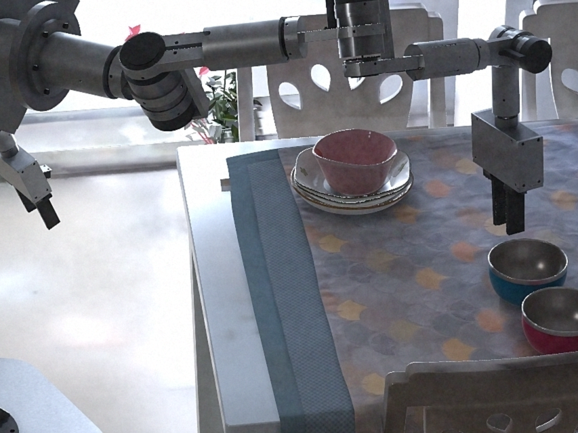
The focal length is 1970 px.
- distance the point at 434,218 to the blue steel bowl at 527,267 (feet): 0.8
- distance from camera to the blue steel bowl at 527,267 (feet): 10.1
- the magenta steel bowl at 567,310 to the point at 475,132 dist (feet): 1.0
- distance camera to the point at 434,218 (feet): 10.7
